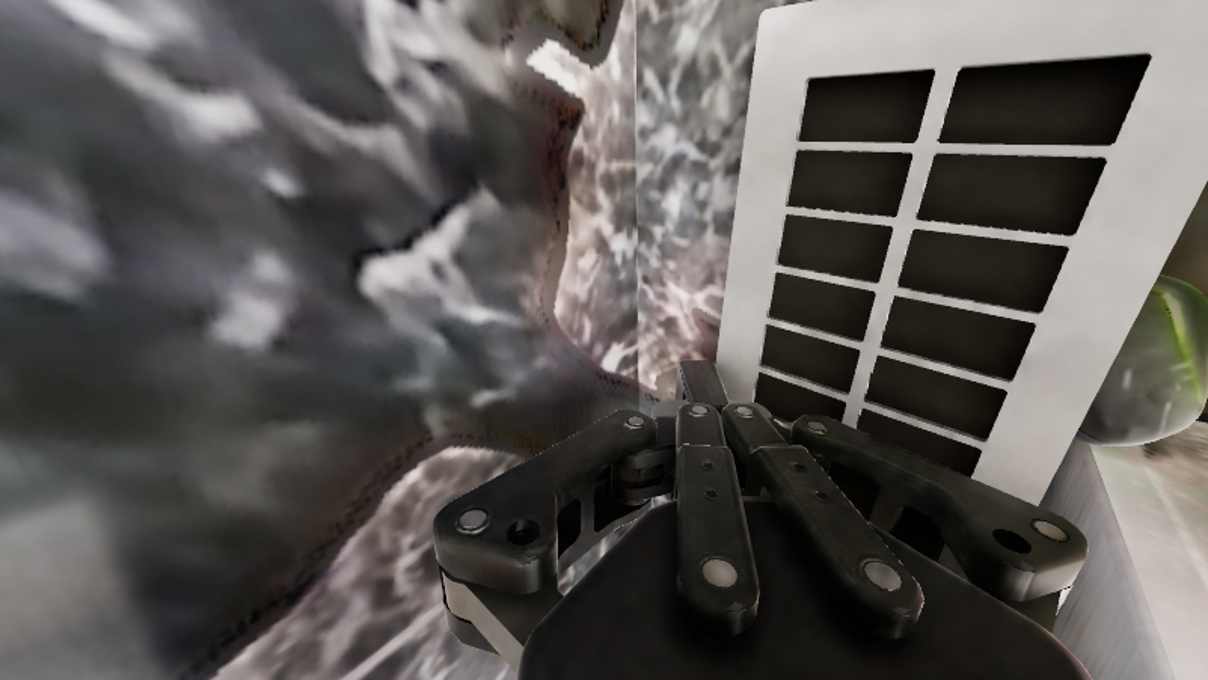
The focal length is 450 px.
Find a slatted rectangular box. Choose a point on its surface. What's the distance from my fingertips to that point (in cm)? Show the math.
Where the fingertips would meet: at (696, 384), depth ≈ 16.9 cm
Slatted rectangular box: at (994, 211), depth ≈ 10.3 cm
Ahead = object depth - fingertip depth = 10.3 - 16.9 = -6.6 cm
Right of the fingertips ≈ 6.0 cm
Down from the fingertips ≈ -4.5 cm
Distance = √(ahead² + right² + down²) = √((-6.6)² + 6.0² + (-4.5)²) = 10.0 cm
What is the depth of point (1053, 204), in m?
0.096
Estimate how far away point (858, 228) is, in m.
0.123
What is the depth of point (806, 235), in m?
0.133
